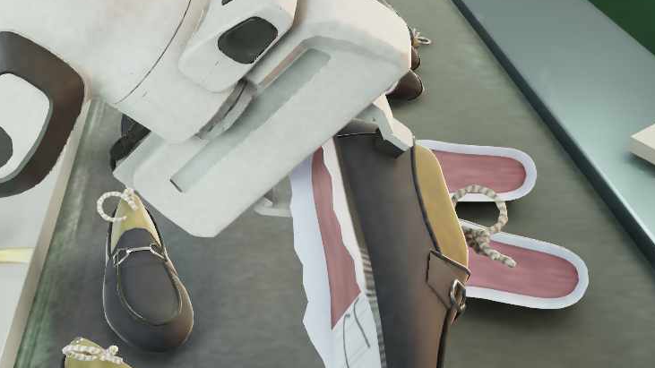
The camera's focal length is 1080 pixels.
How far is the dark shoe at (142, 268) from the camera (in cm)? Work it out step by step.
Actual span ≈ 7.3 cm
Endpoints: (103, 286), (168, 258)
Apparent span = √((168 - 103)² + (286 - 258)²) = 71 px
Depth = focal length · actual span / apparent span = 1080 · 7.3 / 71 = 111.0 cm
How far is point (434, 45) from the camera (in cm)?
191.0
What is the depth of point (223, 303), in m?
1.133
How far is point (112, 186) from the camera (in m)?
1.417
